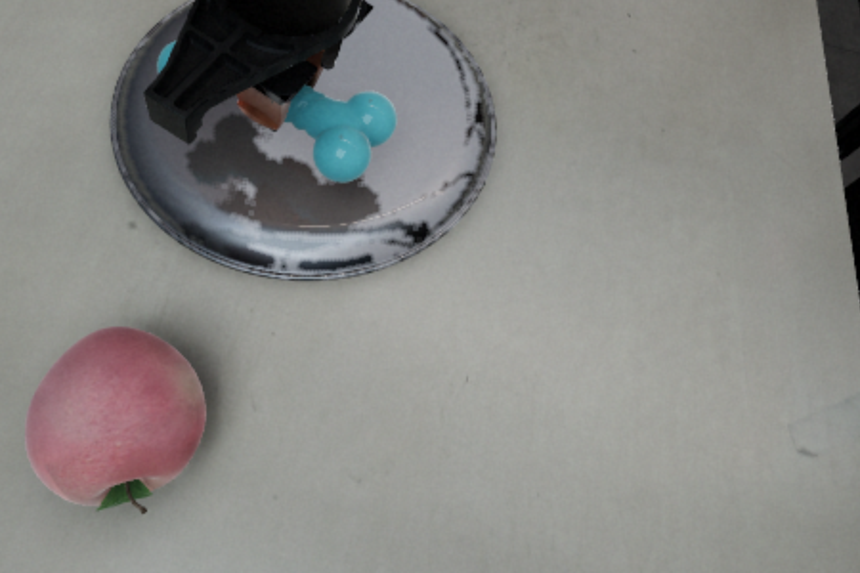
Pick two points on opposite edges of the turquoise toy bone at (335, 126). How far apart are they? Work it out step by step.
True size ≈ 4.5 cm
Opposite edges: (313, 149), (371, 91)
Apparent size = √((371 - 313)² + (149 - 91)²) = 82 px
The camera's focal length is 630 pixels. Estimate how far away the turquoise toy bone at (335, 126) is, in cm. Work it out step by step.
Depth = focal length × true size / apparent size = 630 × 4.5 / 82 = 34.6 cm
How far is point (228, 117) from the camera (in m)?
0.397
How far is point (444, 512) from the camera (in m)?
0.321
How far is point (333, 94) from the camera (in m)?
0.415
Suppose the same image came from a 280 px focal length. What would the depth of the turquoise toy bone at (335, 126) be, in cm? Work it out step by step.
Depth = focal length × true size / apparent size = 280 × 4.5 / 82 = 15.4 cm
